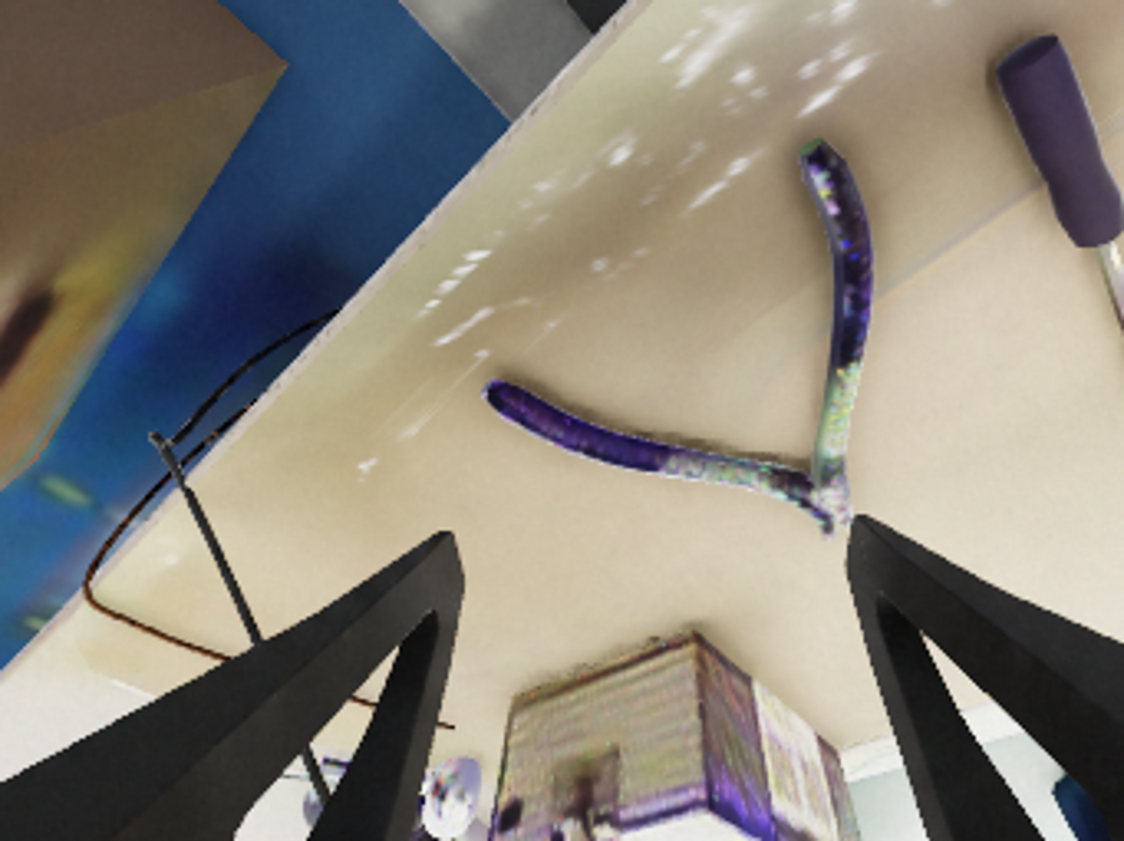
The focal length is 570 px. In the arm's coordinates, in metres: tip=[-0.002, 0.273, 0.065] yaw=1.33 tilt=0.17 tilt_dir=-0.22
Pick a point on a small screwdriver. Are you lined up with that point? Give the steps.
Small screwdriver: pixel (1066, 120)
Spot straight below the gripper: (643, 337)
Error right in the image ≈ 0.097 m
Error up in the image ≈ 0.059 m
Image right, in the arm's axes = (cos(yaw), sin(yaw)) = (cos(1.33), sin(1.33)) = (0.238, 0.971)
Image up, in the arm's axes = (-sin(yaw), cos(yaw)) = (-0.971, 0.238)
Move = error right × image right + error up × image up = 0.097 × (0.238, 0.971) + 0.059 × (-0.971, 0.238) = (-0.034, 0.108) m
Target = tip + move = (-0.002, 0.273) + (-0.034, 0.108) = (-0.036, 0.381) m
Length of the move = √((-0.034)² + 0.108²) = 0.113 m
Lined up (within 0.02 m)? 0.113 ≥ 0.02, so no
